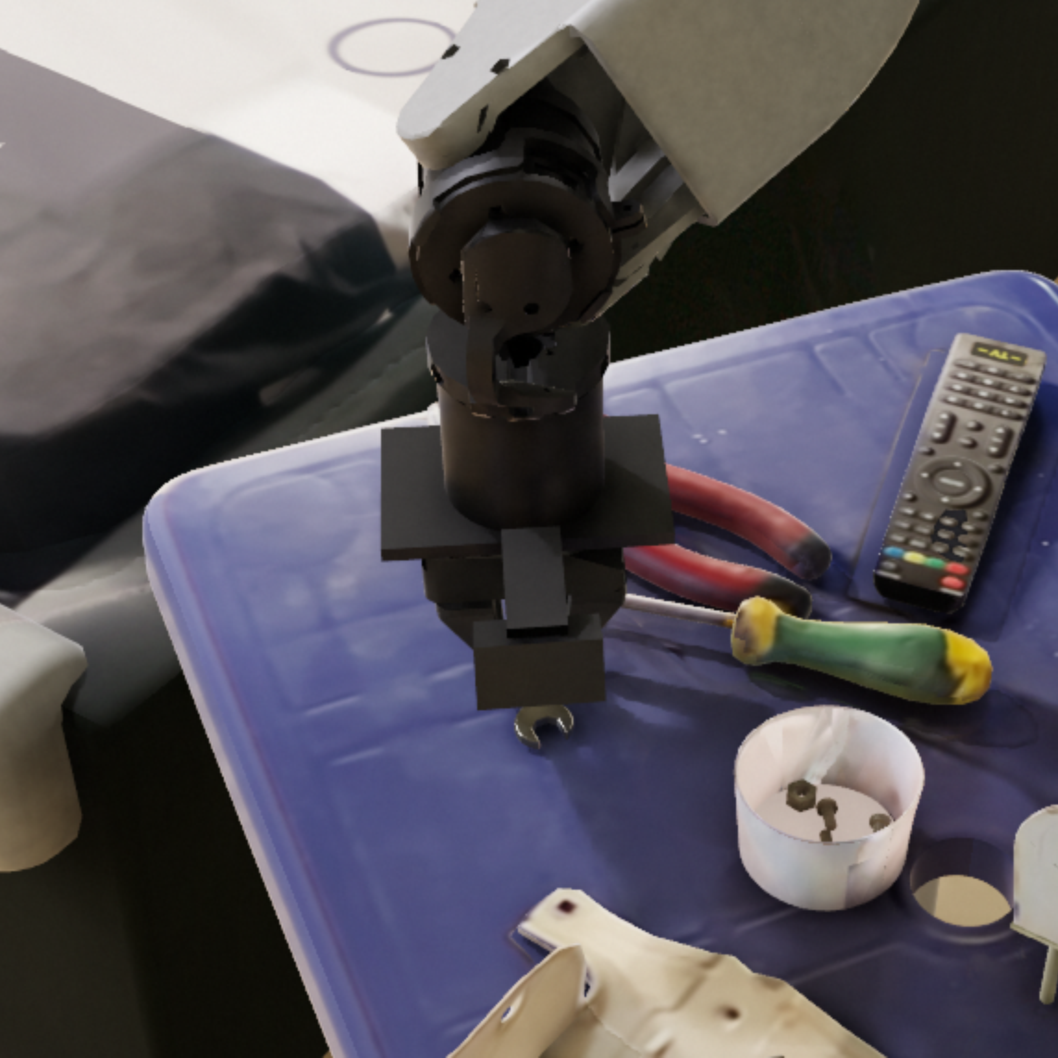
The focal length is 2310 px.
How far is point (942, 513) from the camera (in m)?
0.96
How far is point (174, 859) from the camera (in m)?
1.26
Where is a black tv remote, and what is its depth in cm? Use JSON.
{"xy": [990, 393], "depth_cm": 101.7}
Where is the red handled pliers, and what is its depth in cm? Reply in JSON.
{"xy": [799, 539], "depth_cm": 93.9}
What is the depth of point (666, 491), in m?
0.83
